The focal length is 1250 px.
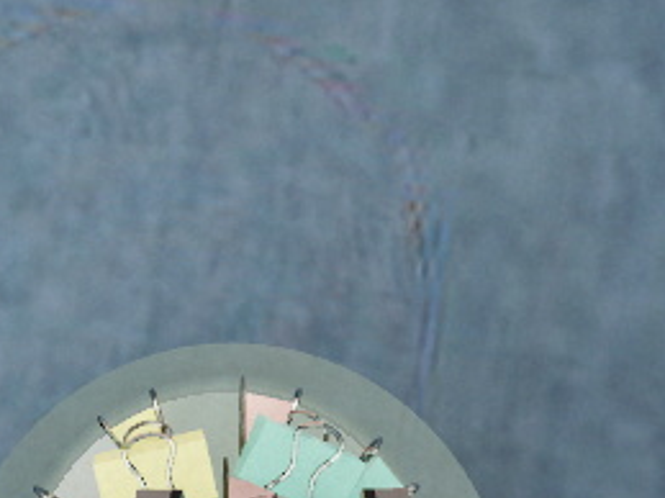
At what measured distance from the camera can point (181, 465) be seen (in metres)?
0.231

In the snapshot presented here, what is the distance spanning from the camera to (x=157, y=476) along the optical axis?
23.0 cm

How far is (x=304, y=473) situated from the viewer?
0.235 m

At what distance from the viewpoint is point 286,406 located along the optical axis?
0.242m

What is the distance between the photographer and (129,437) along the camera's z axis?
238 mm

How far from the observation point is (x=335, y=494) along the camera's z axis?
23.7 cm
